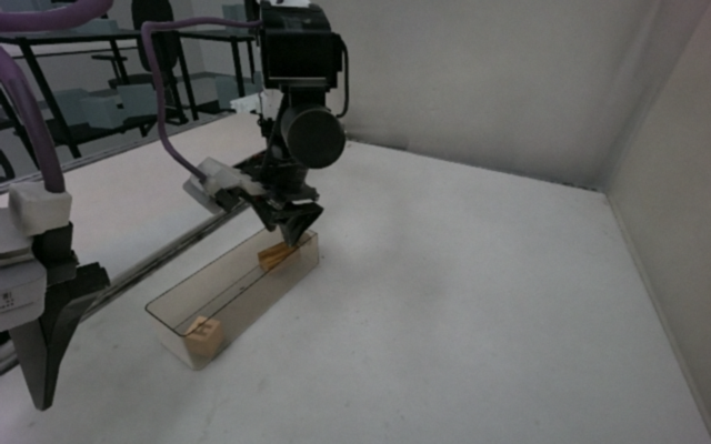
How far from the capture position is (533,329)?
42.5cm

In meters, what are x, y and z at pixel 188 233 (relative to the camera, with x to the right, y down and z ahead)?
(-0.304, 0.021, 0.575)

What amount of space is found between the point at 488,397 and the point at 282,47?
428 mm

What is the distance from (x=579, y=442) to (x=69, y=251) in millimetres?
443

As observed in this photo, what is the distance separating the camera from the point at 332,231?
0.589 metres

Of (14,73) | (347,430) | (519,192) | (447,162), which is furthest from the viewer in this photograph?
(447,162)

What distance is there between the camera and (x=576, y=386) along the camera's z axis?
0.361 meters

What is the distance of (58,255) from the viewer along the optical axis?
0.468 feet

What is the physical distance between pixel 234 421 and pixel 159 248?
0.331 metres

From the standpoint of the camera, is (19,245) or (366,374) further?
(366,374)

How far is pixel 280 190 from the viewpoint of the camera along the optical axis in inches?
14.76

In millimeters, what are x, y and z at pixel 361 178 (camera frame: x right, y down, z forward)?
(15, -108, 778)

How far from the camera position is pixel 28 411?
315mm

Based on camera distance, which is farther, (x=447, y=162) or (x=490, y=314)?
(x=447, y=162)

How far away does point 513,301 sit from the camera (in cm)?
46.5

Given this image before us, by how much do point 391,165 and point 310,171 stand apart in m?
0.217

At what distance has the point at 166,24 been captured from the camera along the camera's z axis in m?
0.271

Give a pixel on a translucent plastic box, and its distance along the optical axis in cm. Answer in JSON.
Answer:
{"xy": [221, 288], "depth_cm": 44.6}
